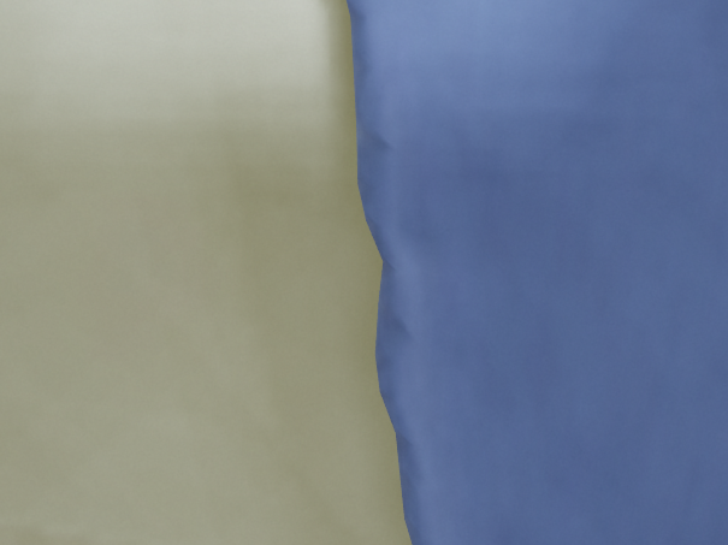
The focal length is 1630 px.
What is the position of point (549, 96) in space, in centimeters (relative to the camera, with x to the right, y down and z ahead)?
(1.3, -1.2, 11.2)

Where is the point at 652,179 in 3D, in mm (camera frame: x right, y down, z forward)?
(20, -6, 114)

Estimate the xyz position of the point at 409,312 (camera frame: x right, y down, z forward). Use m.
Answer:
(0.003, 0.003, 0.124)

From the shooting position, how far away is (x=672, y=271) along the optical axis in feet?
0.385

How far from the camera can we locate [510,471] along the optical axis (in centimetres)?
12.9

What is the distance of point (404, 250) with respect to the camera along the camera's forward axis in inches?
4.78

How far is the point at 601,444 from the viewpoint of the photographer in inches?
4.96

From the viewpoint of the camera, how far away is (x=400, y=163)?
11.7 centimetres

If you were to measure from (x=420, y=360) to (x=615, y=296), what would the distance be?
1.6 centimetres

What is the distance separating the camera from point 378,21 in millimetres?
112

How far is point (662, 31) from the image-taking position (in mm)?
108

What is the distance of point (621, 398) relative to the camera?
124 millimetres

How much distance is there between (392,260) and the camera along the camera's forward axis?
0.123m
